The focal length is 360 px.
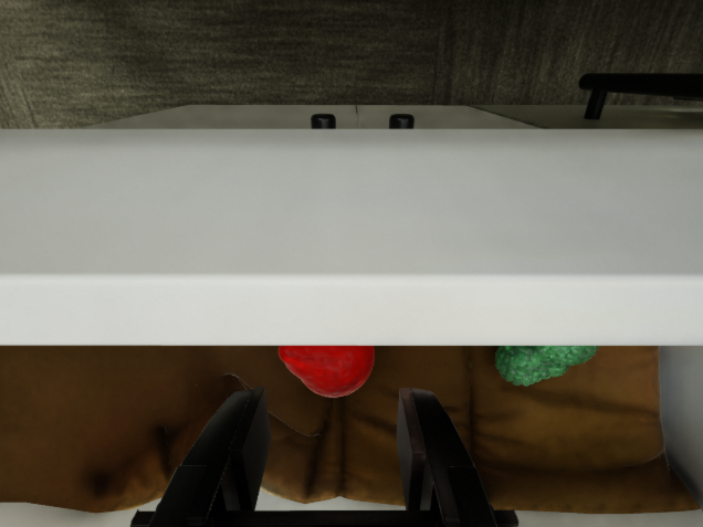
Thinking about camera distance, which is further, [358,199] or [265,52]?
[265,52]

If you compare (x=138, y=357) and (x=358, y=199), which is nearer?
(x=358, y=199)

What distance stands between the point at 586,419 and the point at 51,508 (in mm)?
252

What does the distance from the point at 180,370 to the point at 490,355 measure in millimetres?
149

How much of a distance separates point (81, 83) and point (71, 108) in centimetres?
4.4

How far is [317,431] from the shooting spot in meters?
0.175

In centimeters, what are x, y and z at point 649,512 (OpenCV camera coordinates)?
(13.7, 11.4, 16.4)

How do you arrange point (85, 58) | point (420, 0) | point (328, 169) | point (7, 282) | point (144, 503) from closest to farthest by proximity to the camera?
point (7, 282) → point (328, 169) → point (144, 503) → point (420, 0) → point (85, 58)

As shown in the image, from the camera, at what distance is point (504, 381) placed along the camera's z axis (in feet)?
0.563

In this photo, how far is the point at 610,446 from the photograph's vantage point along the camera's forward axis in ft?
0.562

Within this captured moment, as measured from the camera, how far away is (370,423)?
173mm

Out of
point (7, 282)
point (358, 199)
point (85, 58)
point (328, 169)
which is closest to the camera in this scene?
point (7, 282)

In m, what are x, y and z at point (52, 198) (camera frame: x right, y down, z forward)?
(-0.063, -0.014, 0.075)

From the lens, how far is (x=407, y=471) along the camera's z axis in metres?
0.110

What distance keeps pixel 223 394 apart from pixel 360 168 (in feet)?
0.495

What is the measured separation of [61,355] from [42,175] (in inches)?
4.62

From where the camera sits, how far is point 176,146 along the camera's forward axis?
0.412ft

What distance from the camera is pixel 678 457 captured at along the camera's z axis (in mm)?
179

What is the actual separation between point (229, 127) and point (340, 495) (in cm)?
27.7

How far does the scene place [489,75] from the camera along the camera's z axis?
521 millimetres

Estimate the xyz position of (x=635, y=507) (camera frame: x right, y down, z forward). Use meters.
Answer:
(0.131, 0.113, 0.165)

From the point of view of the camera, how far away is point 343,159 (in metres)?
0.107

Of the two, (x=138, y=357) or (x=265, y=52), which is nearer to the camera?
(x=138, y=357)
